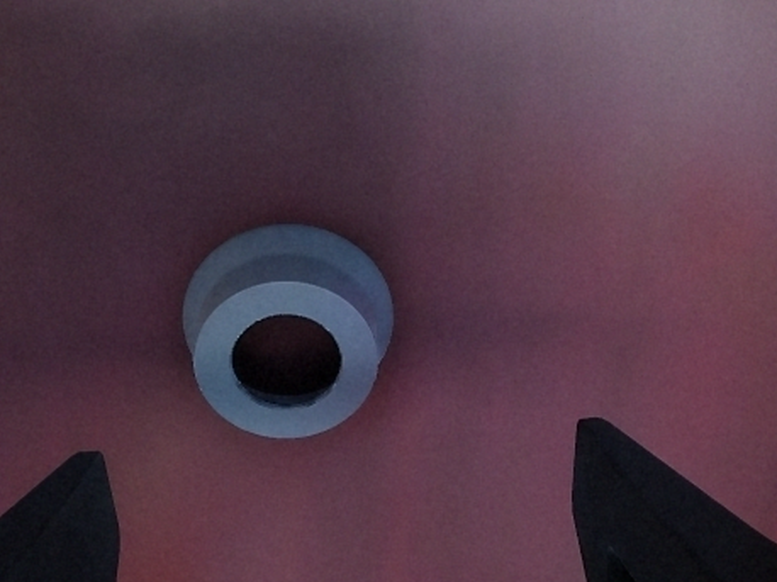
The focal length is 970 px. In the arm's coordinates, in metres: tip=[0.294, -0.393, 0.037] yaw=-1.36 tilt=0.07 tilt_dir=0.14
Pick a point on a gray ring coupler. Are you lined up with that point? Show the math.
Gray ring coupler: at (218, 297)
Going straight down, the gripper lands at: (336, 250)
Error right in the image ~ -0.020 m
Error up in the image ~ -0.003 m
Image right, in the arm's axes = (cos(yaw), sin(yaw)) = (cos(-1.36), sin(-1.36)) = (0.209, -0.978)
Image up, in the arm's axes = (-sin(yaw), cos(yaw)) = (0.978, 0.209)
Move = error right * image right + error up * image up = -0.020 * (0.209, -0.978) + (-0.003) * (0.978, 0.209) = (-0.007, 0.019) m
Target = tip + move = (0.294, -0.393) + (-0.007, 0.019) = (0.287, -0.374) m
Length of the move = sqrt((-0.007)**2 + 0.019**2) = 0.02025 m
Lined up (within 0.02 m)? 0.02025 >= 0.02, so no
